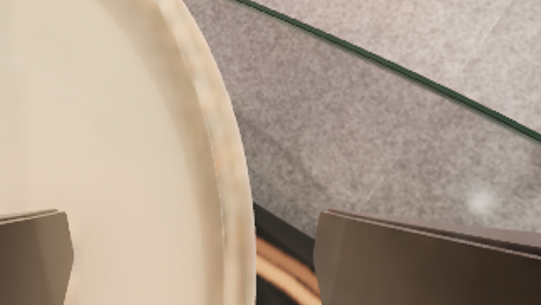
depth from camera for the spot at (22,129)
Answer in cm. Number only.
14.1

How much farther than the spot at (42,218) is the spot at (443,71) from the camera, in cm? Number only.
40.3

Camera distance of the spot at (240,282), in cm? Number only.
10.4

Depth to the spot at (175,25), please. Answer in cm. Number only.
10.8

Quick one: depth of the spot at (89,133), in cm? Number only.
13.5

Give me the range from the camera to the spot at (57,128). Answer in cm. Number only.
13.8

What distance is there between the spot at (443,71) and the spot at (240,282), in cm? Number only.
41.5

